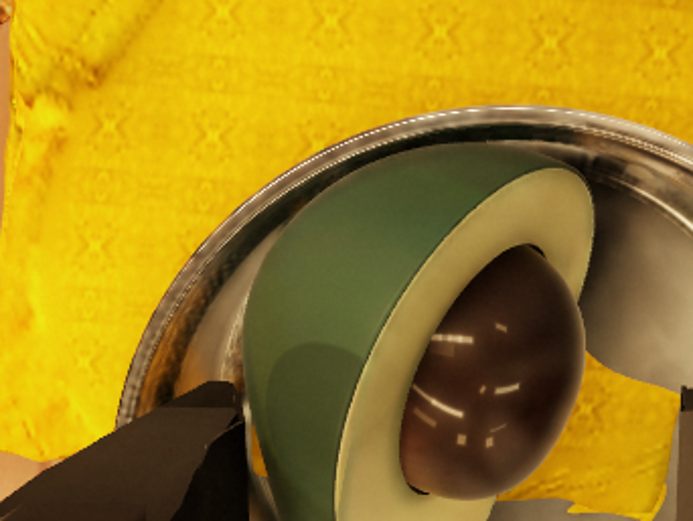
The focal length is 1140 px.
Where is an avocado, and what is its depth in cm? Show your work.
Location: (424, 288)
Endpoints: (241, 351), (585, 351)
Apparent size = 585 - 241 = 344 px
Actual size: about 3.9 cm
Distance from the camera = focal length * actual size / apparent size = 1140 * 3.9 / 344 = 12.9 cm
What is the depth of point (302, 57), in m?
0.161
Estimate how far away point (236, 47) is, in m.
0.161
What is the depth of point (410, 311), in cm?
11.8
